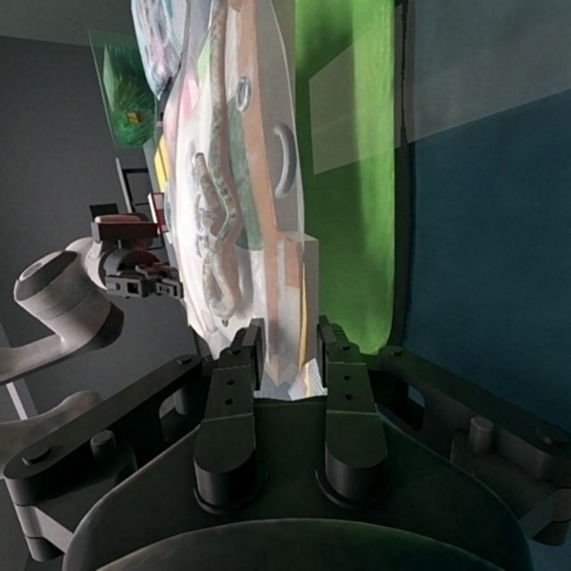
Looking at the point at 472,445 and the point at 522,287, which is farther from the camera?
the point at 522,287

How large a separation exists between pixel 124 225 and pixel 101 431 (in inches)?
17.13

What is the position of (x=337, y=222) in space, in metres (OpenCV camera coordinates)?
(0.033, -0.040, 0.181)

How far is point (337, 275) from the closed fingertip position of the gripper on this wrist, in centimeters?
6.3

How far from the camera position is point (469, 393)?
0.08 m

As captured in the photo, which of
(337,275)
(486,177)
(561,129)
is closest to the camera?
(561,129)

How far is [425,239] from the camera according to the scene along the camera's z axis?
0.14 metres

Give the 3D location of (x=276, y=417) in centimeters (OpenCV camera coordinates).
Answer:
(-0.3, 3.6, 7.7)

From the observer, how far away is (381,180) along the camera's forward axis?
0.472 feet

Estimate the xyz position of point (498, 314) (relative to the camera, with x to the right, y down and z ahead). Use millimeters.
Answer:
(85, 12, 114)

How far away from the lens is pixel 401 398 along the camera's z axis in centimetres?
10.6

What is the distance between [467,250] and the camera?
0.390 feet

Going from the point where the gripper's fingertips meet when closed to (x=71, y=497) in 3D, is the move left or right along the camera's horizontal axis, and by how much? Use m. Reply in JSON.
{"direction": "left", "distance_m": 0.051}

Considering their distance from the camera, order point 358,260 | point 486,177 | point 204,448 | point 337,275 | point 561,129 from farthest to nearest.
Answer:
point 337,275 → point 358,260 → point 486,177 → point 561,129 → point 204,448

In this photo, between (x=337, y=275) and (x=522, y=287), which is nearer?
(x=522, y=287)

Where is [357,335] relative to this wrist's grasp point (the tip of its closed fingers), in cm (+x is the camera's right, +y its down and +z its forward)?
(4.6, 0.6, 3.8)

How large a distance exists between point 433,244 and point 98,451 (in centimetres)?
14.3

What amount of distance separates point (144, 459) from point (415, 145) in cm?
16.0

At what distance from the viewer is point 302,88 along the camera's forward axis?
0.18 metres

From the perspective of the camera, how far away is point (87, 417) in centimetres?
8.0

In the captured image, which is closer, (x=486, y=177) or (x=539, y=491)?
(x=539, y=491)

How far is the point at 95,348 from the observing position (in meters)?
0.52

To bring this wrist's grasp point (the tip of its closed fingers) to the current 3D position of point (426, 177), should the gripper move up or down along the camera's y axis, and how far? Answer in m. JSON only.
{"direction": "up", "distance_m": 0.077}

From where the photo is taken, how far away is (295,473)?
0.06 metres

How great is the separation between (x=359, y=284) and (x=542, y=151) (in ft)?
0.33

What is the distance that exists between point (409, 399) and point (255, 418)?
0.07m

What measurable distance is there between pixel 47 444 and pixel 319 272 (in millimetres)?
174
